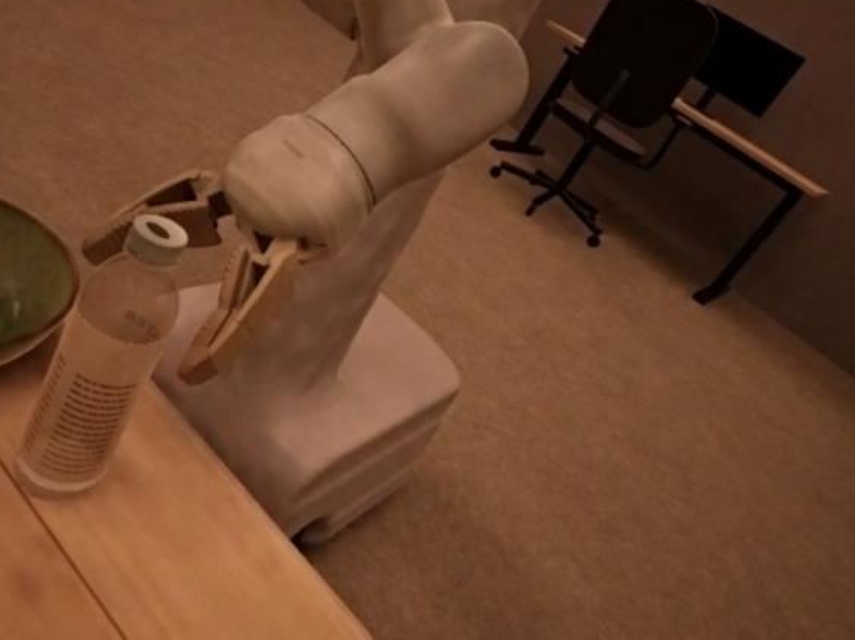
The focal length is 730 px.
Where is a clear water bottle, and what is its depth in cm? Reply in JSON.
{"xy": [49, 454], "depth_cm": 45.8}
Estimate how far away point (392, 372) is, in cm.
113.0
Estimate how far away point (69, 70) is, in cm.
215.0
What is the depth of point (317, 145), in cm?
46.2
